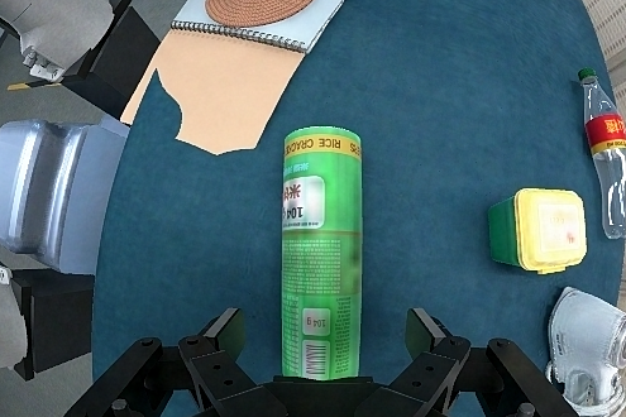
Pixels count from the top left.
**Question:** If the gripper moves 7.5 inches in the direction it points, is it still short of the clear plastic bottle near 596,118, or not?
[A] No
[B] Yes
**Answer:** [A] No

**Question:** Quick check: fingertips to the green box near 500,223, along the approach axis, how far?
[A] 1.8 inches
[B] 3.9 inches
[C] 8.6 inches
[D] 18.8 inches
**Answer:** [B] 3.9 inches

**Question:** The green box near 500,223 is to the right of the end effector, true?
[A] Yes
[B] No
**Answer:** [A] Yes

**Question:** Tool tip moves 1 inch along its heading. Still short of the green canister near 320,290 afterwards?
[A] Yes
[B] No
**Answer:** [A] Yes

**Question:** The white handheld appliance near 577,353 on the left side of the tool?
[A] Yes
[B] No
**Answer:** [B] No

